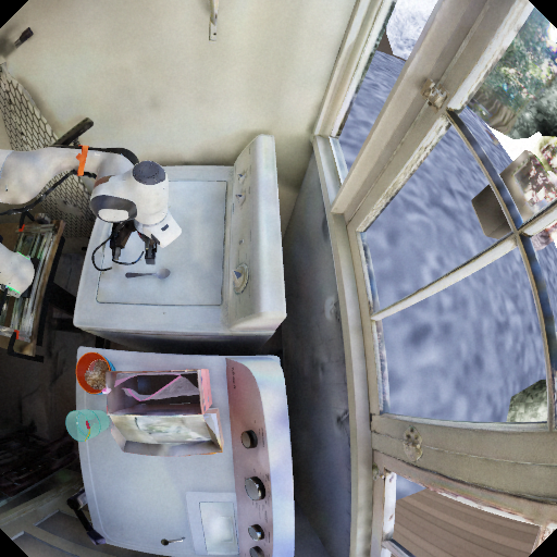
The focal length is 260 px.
What's the depth of the pink-edged plastic bag at (150, 391) in this frame? A rough figure will do.
Answer:
62 cm
What's the depth of the orange box at (163, 421) in this frame? A rough figure will do.
Answer:
45 cm
What's the depth of the point at (273, 528) in this frame? A rough figure will do.
Answer:
42 cm
What's the depth of the orange bowl at (86, 364) in this frame? A rough figure will do.
Answer:
59 cm
What's the depth of the green plastic cup at (79, 429) in this frame? A rough figure will do.
Answer:
48 cm
What's the depth of the control dial at (251, 486) in this frame? A rough figure will do.
Answer:
49 cm
